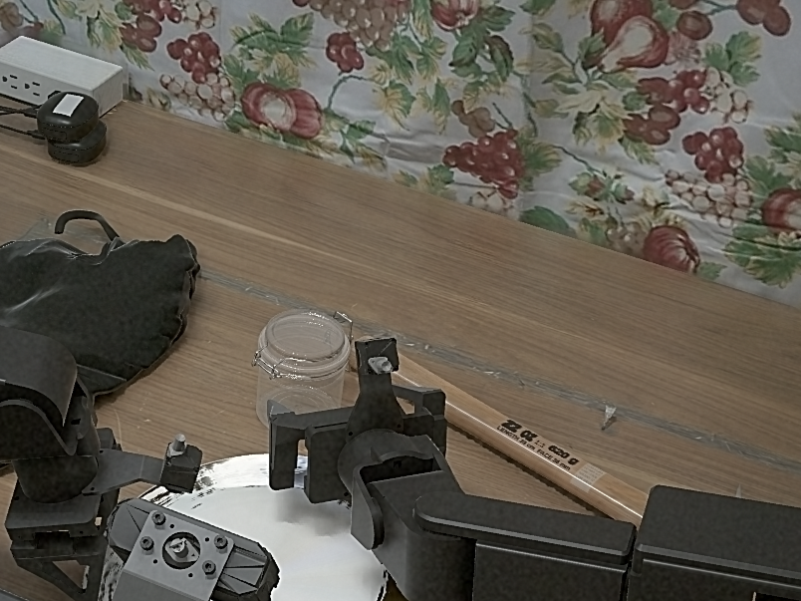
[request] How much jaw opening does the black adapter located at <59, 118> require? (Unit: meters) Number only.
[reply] 0.07
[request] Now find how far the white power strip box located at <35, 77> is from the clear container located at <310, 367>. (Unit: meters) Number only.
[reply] 0.64
